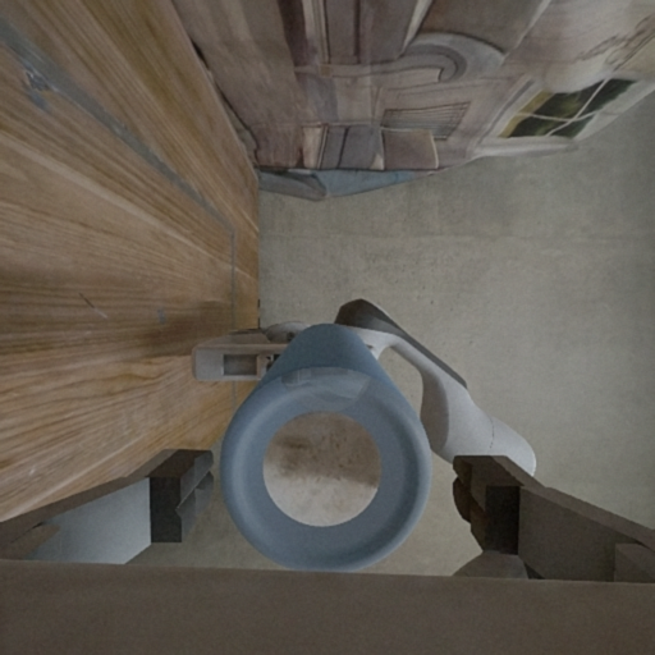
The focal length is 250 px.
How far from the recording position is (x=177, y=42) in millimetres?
392

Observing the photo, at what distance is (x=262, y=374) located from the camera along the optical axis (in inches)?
8.62

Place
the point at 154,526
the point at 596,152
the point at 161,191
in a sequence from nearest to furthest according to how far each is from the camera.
the point at 154,526, the point at 161,191, the point at 596,152

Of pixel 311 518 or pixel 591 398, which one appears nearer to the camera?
pixel 311 518

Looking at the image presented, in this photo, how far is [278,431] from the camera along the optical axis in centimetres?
8.1

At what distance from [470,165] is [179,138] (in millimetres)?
891

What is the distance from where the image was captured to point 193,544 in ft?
2.842

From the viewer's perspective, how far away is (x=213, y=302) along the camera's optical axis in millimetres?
520

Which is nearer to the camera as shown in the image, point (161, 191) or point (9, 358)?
point (9, 358)

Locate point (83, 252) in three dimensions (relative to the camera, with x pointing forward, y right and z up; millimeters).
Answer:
(247, -240, 74)

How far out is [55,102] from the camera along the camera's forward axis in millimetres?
220

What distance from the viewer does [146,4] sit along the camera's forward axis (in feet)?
1.073

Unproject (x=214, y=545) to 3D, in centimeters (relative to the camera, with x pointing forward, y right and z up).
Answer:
(86.7, -39.1, -75.3)

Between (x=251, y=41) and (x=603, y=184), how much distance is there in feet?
3.769

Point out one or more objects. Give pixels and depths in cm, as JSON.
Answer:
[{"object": "blue cup", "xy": [331, 449], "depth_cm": 8.1}]

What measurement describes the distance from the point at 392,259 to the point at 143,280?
0.725m

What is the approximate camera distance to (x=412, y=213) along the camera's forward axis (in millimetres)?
858

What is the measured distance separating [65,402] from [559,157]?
1.367 meters
